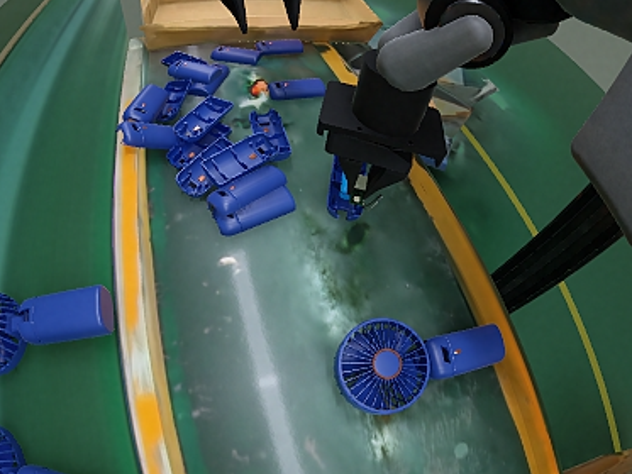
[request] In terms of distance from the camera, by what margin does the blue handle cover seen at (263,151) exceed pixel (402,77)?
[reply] about 0.214 m
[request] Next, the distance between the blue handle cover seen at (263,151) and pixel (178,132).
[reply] about 0.117 m
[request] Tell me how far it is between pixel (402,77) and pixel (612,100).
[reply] about 0.301 m
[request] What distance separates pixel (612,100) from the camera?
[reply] about 0.264 m
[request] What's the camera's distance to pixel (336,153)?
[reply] about 0.260 m
